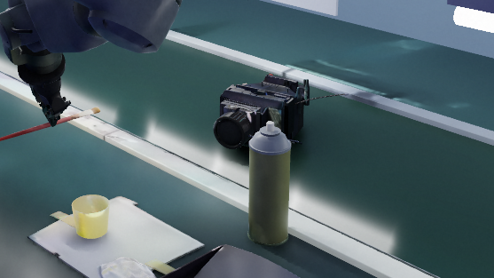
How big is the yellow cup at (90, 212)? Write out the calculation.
Real size: about 7.4 cm
Endpoints: (90, 194), (90, 238)
Size in pixels = 238 - 194 = 44 px
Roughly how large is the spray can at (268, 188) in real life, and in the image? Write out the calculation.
Real size: about 20.2 cm
Endpoints: (268, 246), (270, 120)
Size in pixels = sqrt((270 - 268)^2 + (246 - 120)^2) = 126 px
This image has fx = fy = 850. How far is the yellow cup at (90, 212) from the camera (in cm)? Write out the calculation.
Distance from the camera = focal length * real size / size in pixels = 850 * 7.4 / 44 = 143.0 cm
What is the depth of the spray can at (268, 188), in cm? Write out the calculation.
Distance from the camera = focal length * real size / size in pixels = 850 * 20.2 / 126 = 136.3 cm
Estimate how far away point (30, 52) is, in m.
1.316
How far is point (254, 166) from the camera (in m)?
1.301
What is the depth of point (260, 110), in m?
1.594
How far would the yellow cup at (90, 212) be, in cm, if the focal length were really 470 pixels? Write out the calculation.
Distance from the camera = focal length * real size / size in pixels = 470 * 7.4 / 44 = 79.0 cm
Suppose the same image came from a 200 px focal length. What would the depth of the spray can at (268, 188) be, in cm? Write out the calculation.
Distance from the camera = focal length * real size / size in pixels = 200 * 20.2 / 126 = 32.1 cm
